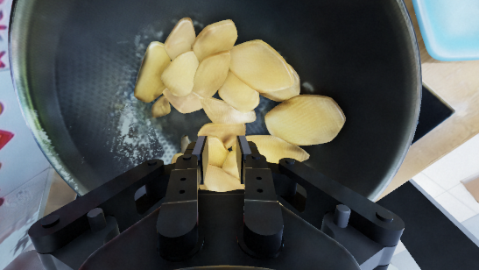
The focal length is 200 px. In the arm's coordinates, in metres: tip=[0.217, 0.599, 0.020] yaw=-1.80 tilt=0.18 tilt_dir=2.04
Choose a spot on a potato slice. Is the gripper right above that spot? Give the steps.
Potato slice: at (180, 71)
Where the gripper would land: (233, 110)
Gap right in the image: about -0.053 m
Gap up in the image: about 0.045 m
Image right, in the arm's axes = (cos(yaw), sin(yaw)) = (cos(-1.80), sin(-1.80)) = (-0.227, -0.974)
Image up, in the arm's axes = (-sin(yaw), cos(yaw)) = (0.974, -0.227)
Move = gap right * image right + gap up * image up = -0.053 * (-0.227, -0.974) + 0.045 * (0.974, -0.227) = (0.056, 0.041) m
Goal = tip + move = (0.217, 0.599) + (0.056, 0.041) = (0.273, 0.640) m
Length of the move = sqrt(0.056^2 + 0.041^2) = 0.069 m
Lined up (within 0.02 m)? 0.069 >= 0.02, so no
